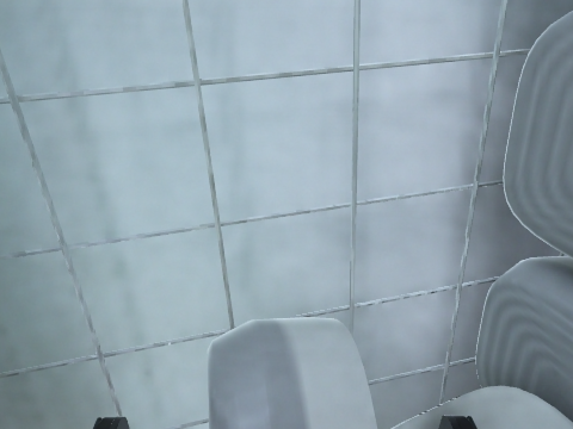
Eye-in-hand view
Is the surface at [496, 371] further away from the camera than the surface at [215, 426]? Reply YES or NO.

YES

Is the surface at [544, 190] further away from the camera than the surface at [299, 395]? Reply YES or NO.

YES

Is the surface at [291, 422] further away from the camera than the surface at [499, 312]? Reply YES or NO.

NO

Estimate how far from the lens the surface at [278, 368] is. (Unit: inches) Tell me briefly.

About 3.8 inches.

